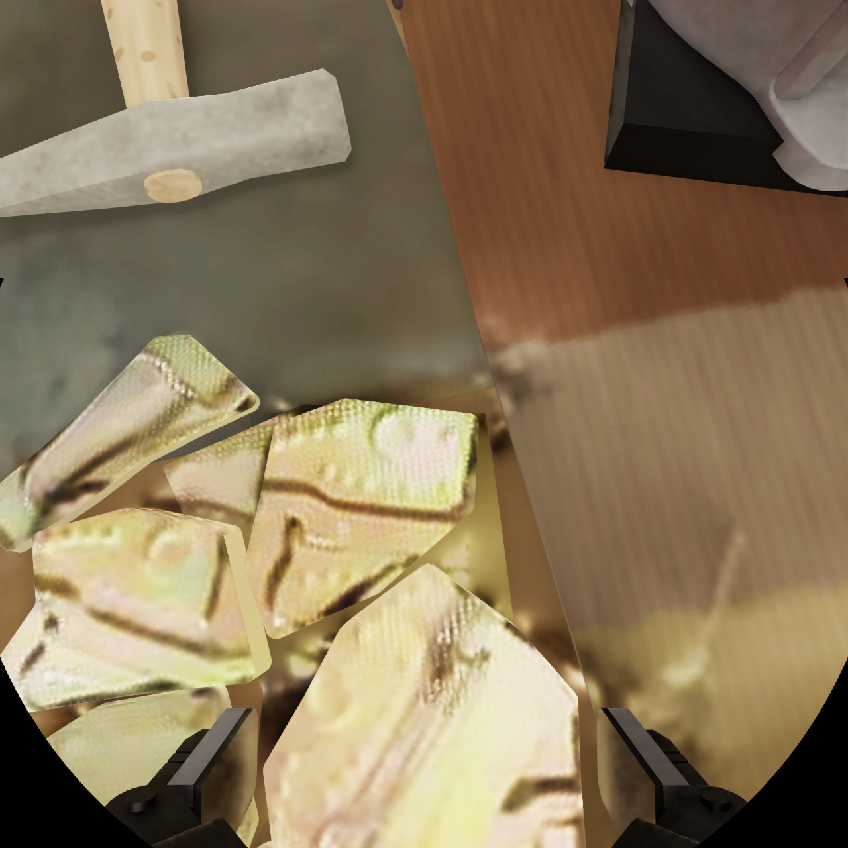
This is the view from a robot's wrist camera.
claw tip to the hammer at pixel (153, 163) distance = 179 mm
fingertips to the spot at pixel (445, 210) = 6 mm to the right, then 154 mm up, then 34 mm forward
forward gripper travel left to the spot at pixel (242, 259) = 33 mm
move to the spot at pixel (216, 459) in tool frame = 62 mm to the left, then 72 mm up, then 17 mm forward
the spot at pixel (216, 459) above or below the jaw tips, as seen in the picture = above
